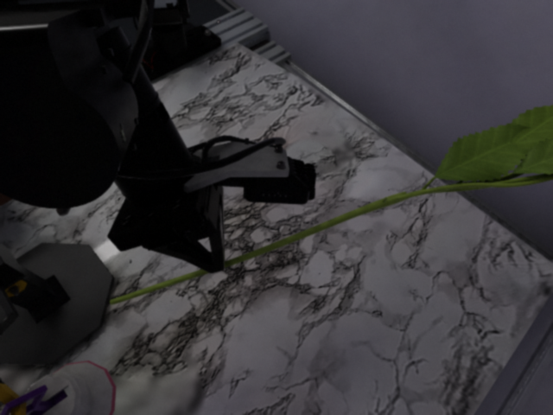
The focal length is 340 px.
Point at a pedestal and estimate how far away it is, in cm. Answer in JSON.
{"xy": [54, 272], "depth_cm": 44.4}
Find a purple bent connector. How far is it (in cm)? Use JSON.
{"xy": [38, 403], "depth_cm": 23.6}
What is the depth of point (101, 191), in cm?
15.0
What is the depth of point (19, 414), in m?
0.21
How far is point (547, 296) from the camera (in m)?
0.47
